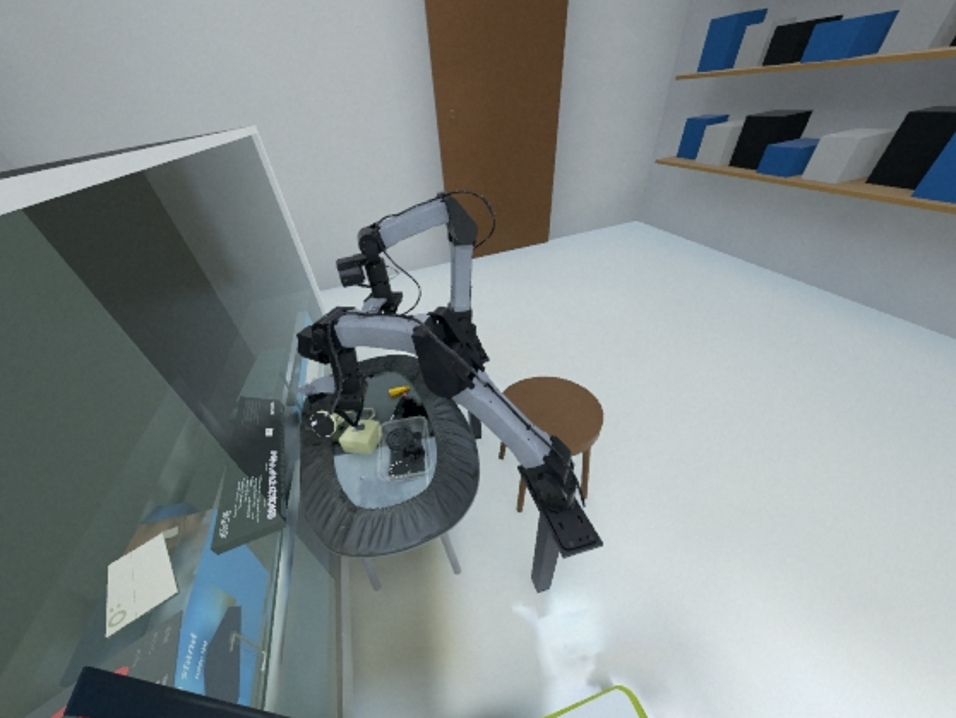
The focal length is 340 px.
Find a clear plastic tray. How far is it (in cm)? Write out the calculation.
Pixel: (382, 458)
Edges: (379, 448), (431, 448)
Size in the image = 431 - 379 = 52 px
True size ~ 13.5 cm
Distance from the camera = focal length * true size / size in the image = 340 * 13.5 / 52 = 88.3 cm
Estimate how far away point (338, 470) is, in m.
0.857
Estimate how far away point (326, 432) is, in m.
0.940
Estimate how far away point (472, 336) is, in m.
1.111
